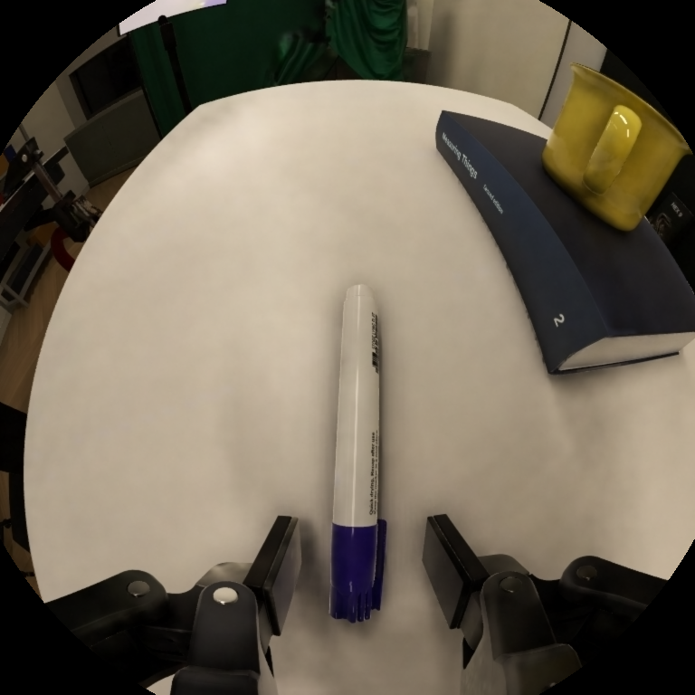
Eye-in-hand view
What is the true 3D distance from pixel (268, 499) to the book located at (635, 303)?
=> ~189 mm
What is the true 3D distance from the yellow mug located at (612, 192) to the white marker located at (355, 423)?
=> ~190 mm
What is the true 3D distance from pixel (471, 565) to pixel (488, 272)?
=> ~141 mm
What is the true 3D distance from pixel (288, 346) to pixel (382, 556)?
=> ~93 mm
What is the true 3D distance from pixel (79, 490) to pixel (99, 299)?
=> ~126 mm
